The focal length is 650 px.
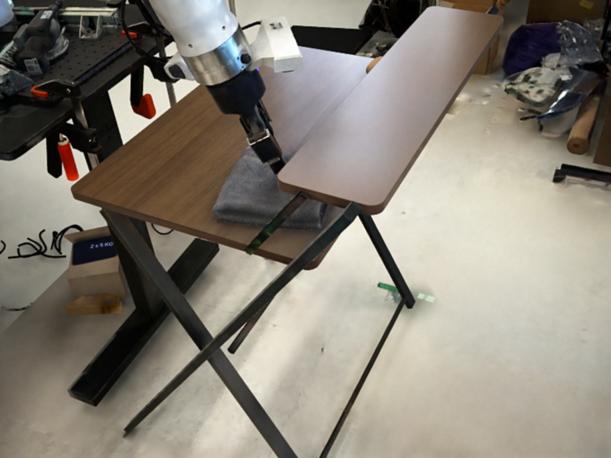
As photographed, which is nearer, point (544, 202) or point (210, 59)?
point (210, 59)

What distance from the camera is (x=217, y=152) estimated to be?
1.13 meters

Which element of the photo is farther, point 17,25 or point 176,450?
point 176,450

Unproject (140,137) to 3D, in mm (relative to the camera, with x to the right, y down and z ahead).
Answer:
(-299, -166, 1178)

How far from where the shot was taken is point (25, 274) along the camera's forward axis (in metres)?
1.96

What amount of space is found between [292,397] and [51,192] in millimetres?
1232

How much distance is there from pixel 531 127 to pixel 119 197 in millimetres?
1835

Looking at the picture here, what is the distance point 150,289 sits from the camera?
1.64m

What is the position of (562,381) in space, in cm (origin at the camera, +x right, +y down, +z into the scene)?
(62.0, 36.8, 157.1)

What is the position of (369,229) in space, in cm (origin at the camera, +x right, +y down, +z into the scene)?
(16.2, 0.1, 164.1)

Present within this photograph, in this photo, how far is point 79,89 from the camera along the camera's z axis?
3.693ft

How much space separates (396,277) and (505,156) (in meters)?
0.85

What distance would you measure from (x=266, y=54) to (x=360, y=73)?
20.28 inches

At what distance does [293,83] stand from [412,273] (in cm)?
78.1

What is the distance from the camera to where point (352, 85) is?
129.0 cm

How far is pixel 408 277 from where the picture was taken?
1865 millimetres

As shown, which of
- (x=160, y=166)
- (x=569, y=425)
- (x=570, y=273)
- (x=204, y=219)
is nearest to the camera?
(x=204, y=219)

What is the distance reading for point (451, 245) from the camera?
6.434 feet

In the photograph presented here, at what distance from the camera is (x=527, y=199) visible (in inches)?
83.11

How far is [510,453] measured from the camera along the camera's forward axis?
1434mm

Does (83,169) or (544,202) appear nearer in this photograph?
(544,202)

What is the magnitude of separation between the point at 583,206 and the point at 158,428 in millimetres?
1447

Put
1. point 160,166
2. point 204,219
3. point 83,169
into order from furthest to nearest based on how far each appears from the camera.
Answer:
point 83,169 → point 160,166 → point 204,219
